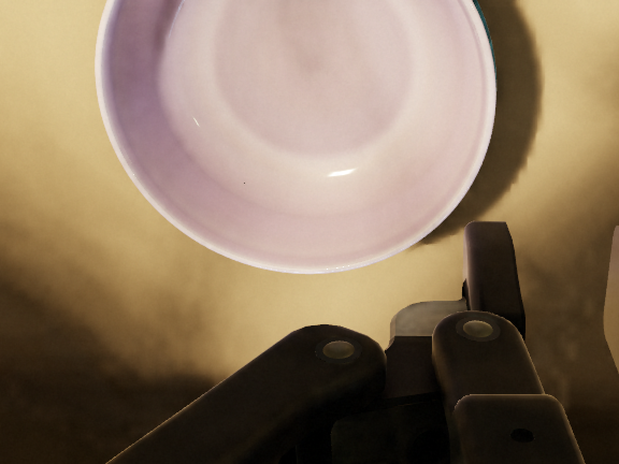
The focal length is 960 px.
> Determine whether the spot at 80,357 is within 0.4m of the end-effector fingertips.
Yes.
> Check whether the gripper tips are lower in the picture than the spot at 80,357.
No.
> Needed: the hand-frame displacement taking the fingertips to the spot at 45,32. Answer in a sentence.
Reaching the spot at 45,32 means the fingers travel 0.150m left, 0.007m up and 0.174m forward.
